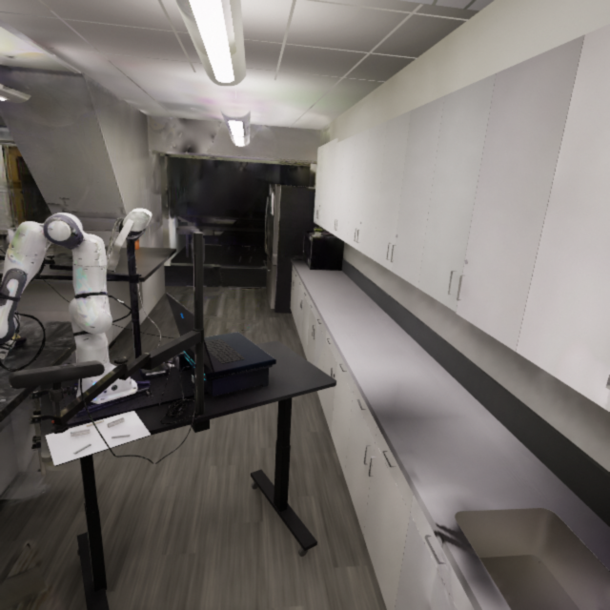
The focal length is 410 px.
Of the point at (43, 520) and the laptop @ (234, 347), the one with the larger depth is the point at (43, 520).
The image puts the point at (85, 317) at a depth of 145 cm.
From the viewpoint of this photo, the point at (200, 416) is 160 cm away.
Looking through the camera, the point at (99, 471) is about 273 cm away.
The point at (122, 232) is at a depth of 169 cm.
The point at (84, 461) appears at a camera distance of 166 cm.
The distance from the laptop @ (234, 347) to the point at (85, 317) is 69 cm.
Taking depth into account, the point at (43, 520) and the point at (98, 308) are 164 cm apart.
